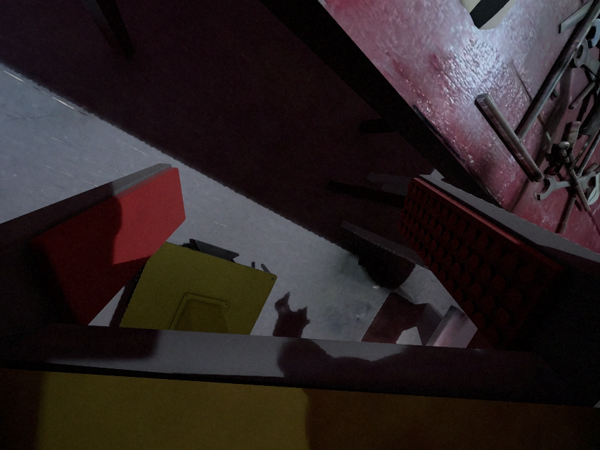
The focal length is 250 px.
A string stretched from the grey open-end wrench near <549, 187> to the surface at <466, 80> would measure 0.25 m.
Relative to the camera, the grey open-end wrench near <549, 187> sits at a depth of 0.39 m.
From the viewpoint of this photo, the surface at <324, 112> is 1.28 m away.
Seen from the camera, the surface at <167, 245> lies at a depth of 0.84 m.
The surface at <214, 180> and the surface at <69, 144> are 0.53 m apart.
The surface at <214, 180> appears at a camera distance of 1.13 m.
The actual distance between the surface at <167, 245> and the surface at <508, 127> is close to 0.90 m.
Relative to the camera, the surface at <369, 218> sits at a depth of 1.62 m.
